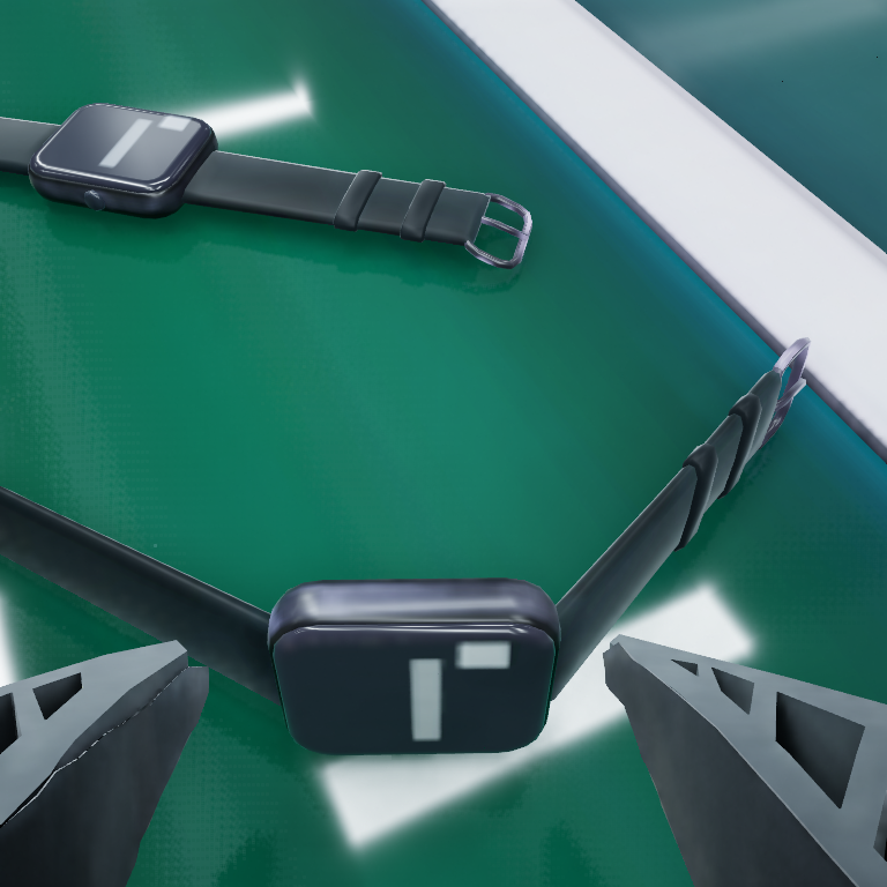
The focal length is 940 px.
Input: Are the gripper and pixel x=268, y=539 aligned to within 4 cm? Yes or no?
Output: Yes.
Input: What is the depth gap between the gripper fingertips and the black watch @ x=132, y=142, along the approach direction only?
Output: 14.4 cm.
Input: The black watch @ x=132, y=142 left of the gripper? Yes or no?
Output: Yes.
Input: Where does pixel x=14, y=77 sit laterally compared with the fingertips?
Output: Left 12.1 cm.
Input: Determine the left-right offset of pixel x=384, y=802 from the fingertips.
Output: Left 0.4 cm.
